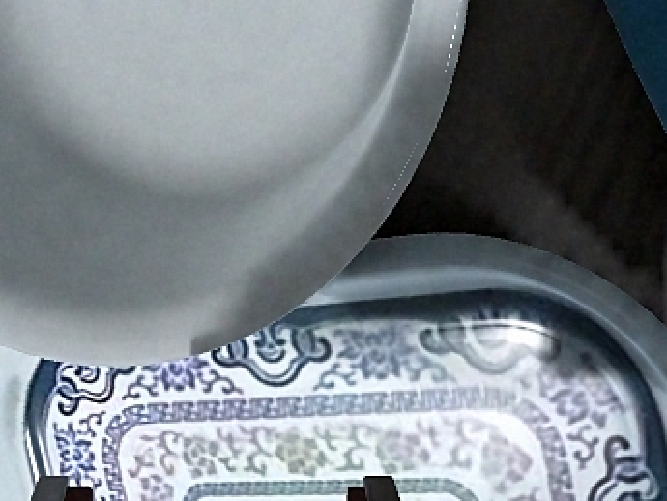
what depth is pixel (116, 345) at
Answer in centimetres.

17.8 cm.

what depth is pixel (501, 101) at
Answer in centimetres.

20.2 cm.

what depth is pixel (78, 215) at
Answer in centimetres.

20.5 cm.

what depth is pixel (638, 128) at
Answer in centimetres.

19.5 cm.

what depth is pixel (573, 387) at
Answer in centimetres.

20.3 cm.

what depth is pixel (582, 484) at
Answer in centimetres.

20.7 cm.

